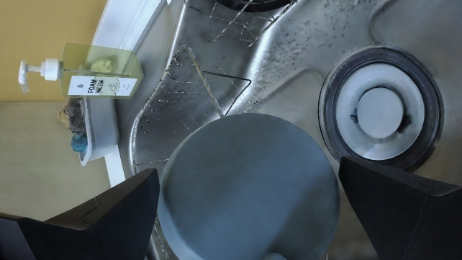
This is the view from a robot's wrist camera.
Query: What translation of the gripper, in its own frame, lands the fingertips on the soap dispenser bottle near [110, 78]? Reply in plain English.
Result: To bring the fingertips to the soap dispenser bottle, the gripper must move 18.0 cm left, 0.2 cm up and 29.6 cm forward.
Query: how do i move the hand so it points straight at the wire sink rack near [200, 71], left/right and up/down
Reply in plain English.
Result: Centering the claw on the wire sink rack near [200, 71] means moving it 3.3 cm left and 1.7 cm up.
Query: Estimate how far from the lens the wire sink rack near [200, 71] is. Reply in plain English.
Result: The wire sink rack near [200, 71] appears at a camera distance of 31.3 cm.
Query: How far off are the gripper fingertips from the grey drain cover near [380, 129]? Reply in plain English.
Result: The gap from the gripper tips to the grey drain cover is around 31.4 cm.
